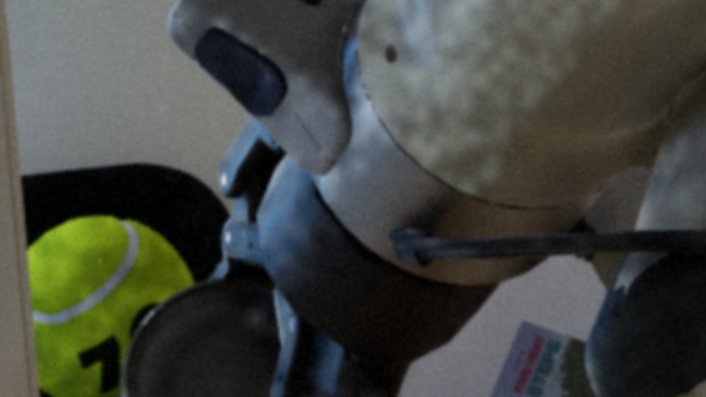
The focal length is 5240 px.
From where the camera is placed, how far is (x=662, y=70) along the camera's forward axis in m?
1.425

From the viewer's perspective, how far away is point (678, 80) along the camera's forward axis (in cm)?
143.8

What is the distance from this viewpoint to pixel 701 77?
4.751ft

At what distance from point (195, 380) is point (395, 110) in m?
0.207

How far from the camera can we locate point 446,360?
6.725 feet

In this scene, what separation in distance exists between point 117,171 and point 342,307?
0.311 metres

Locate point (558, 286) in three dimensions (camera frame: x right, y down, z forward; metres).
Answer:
(0.081, 0.035, 2.066)

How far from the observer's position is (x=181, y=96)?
6.265 ft

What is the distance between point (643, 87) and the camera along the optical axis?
4.692ft

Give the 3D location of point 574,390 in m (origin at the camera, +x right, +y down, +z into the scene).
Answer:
(0.086, 0.075, 2.043)

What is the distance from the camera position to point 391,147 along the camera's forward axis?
1.477m

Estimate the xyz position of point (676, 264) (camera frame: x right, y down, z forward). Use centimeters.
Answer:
(8.6, 1.8, 139.1)

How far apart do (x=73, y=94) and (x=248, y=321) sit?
26.9 cm

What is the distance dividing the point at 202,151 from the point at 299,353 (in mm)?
318

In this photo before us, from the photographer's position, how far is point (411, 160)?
4.838 ft

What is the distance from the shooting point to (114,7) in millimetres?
1927
